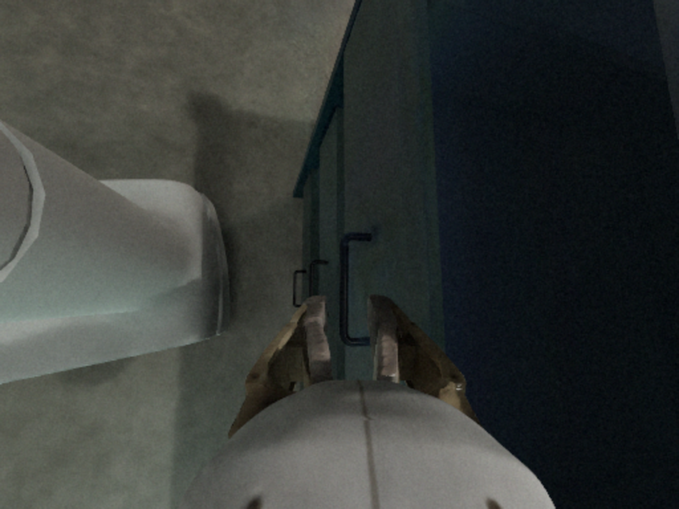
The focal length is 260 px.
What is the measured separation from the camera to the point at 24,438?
63.5cm

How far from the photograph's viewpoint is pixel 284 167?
90.3 cm

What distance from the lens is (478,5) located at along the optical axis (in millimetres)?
249

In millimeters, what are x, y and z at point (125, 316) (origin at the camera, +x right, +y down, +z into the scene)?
(-388, 112, 479)

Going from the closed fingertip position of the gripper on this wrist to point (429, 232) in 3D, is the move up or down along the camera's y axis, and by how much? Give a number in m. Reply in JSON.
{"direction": "up", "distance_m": 0.052}

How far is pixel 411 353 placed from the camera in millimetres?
133

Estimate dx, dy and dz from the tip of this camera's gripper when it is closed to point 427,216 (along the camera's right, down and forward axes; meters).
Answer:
(0.061, -0.065, 0.015)

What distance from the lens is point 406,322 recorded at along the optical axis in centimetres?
14.0

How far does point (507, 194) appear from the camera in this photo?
364mm

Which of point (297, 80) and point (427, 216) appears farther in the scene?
point (297, 80)

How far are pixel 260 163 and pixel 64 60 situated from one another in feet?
1.962

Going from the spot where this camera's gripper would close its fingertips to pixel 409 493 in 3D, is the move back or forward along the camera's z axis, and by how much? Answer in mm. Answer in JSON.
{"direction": "back", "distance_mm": 139}

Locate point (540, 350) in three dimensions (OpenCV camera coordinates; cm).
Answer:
(26.2, 12.6, 34.5)

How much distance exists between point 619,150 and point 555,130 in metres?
0.150

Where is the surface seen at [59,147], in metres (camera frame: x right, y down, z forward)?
(-0.773, -0.294, 0.729)

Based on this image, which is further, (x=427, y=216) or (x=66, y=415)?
(x=66, y=415)

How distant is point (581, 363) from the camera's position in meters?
0.363

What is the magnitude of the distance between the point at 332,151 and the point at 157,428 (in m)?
0.842

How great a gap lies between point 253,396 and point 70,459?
961 millimetres

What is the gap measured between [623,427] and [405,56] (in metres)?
0.551

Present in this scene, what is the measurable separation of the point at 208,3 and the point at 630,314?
1.393 meters

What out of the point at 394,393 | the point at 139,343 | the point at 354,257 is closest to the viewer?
the point at 394,393

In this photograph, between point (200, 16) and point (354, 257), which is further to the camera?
point (200, 16)

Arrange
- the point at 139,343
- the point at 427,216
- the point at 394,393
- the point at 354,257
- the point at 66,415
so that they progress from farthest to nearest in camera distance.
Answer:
1. the point at 66,415
2. the point at 139,343
3. the point at 354,257
4. the point at 427,216
5. the point at 394,393

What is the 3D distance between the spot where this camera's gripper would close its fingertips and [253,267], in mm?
702

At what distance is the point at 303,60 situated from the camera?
0.975 metres

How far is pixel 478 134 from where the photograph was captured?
36.3 centimetres
